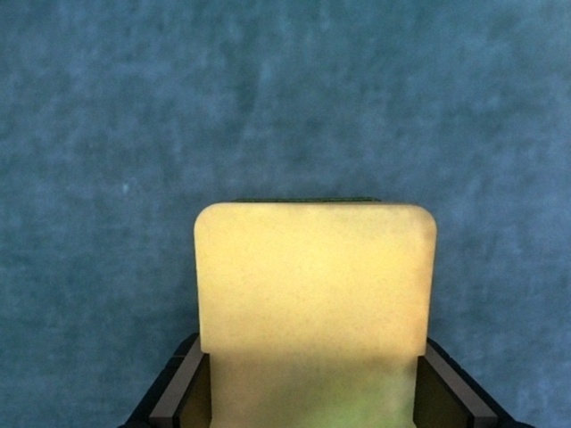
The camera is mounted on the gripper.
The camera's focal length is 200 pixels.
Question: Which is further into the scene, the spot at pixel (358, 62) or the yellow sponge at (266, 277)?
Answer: The spot at pixel (358, 62).

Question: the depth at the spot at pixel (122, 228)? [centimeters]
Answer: About 8.8 cm.

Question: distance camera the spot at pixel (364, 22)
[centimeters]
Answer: About 7.8 cm.

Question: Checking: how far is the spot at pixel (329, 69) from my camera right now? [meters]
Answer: About 0.080 m.

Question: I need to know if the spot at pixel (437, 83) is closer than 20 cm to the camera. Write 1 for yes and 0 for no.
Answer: 1

